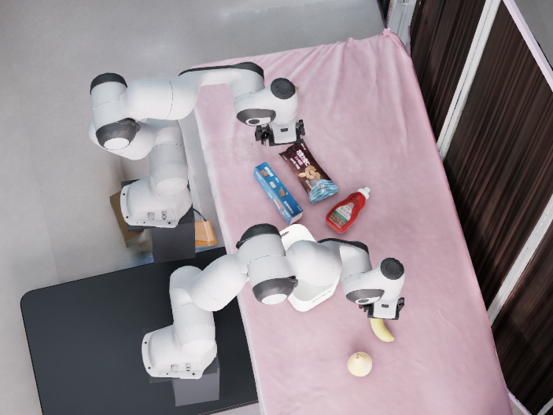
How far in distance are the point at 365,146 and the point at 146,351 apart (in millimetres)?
984

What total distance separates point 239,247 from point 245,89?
47.5cm

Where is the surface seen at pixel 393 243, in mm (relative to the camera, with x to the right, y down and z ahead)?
(368, 112, 4368)

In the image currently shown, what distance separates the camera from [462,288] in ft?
14.15

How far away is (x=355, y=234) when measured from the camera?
437.5 cm

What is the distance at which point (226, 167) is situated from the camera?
14.612 ft

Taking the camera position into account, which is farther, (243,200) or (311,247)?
(243,200)

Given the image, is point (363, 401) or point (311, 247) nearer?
point (311, 247)

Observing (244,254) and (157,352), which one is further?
(157,352)

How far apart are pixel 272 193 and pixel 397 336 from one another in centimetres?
59.3

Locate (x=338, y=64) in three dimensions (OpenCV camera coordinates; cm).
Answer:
(20.7, -47.8, 463.2)

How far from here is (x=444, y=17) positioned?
14.784 ft

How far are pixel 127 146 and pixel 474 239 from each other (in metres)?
1.30

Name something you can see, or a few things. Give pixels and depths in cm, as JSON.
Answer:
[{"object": "red ketchup bottle", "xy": [355, 203], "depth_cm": 437.6}, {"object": "yellow pear", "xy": [358, 363], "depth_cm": 410.2}, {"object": "yellow banana", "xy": [381, 330], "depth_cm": 420.6}, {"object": "blue cookie box", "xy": [295, 213], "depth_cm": 433.3}]

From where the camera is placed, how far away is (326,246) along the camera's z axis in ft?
12.25

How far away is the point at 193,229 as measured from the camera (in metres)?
4.45

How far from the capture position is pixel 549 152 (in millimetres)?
3761

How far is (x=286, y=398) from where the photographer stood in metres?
4.14
